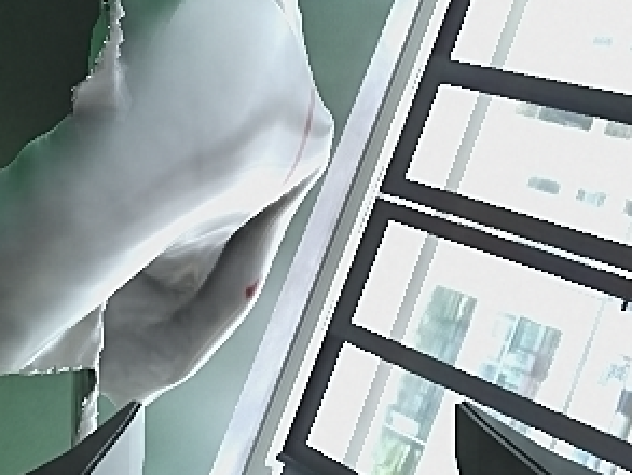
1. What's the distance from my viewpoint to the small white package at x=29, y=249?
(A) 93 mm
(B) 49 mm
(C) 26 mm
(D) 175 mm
A
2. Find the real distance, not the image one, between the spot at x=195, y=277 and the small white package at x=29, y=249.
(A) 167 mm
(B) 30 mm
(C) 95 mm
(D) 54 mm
A
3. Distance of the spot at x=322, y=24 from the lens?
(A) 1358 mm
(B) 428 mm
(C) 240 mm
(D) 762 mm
B
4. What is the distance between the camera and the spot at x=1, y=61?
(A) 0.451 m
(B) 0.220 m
B
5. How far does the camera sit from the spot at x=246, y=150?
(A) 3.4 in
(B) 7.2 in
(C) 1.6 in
B
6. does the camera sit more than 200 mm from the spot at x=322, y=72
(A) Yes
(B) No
A
